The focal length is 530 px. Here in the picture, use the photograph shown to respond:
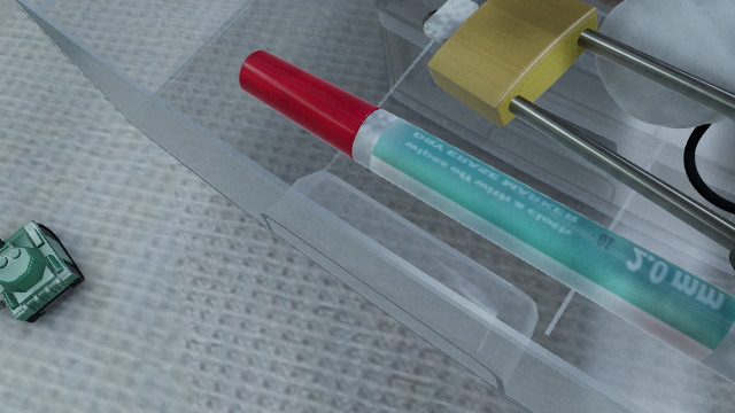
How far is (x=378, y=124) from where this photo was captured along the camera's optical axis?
0.14 m

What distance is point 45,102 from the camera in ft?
1.17

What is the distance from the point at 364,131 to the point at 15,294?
0.777 feet

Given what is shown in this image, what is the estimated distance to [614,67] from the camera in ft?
0.43

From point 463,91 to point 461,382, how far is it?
0.16 metres

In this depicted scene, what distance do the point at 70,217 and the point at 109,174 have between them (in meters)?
0.03

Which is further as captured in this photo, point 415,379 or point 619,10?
point 415,379

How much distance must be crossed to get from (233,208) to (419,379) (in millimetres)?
139

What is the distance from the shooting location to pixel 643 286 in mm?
110

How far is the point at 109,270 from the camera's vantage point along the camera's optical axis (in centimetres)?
29.7

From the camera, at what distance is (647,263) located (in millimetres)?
112

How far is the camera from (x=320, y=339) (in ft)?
0.87

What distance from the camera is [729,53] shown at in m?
0.12

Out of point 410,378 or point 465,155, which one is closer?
point 465,155

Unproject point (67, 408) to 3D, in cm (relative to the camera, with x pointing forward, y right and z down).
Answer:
(26.6, -15.1, 10.2)

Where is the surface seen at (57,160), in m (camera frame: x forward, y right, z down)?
(0.335, -0.196, -0.029)

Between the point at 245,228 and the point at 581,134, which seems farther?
the point at 245,228
